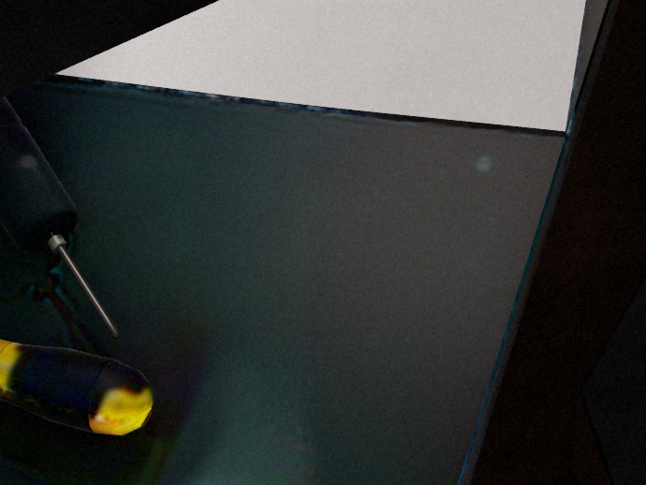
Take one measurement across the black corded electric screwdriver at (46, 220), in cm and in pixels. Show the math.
Actual size ≈ 2.9 cm
Edge pixels: (15, 243), (72, 202)
Size in pixels = √((72 − 15)² + (243 − 202)²) = 70 px
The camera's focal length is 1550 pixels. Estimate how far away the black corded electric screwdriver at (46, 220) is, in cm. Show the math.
Distance from the camera = focal length × actual size / size in pixels = 1550 × 2.9 / 70 = 64.2 cm
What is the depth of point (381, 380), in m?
0.605
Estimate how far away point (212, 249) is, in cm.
63.8
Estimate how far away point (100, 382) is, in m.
0.601
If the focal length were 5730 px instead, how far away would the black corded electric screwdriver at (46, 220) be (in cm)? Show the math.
Distance from the camera = focal length × actual size / size in pixels = 5730 × 2.9 / 70 = 237.4 cm
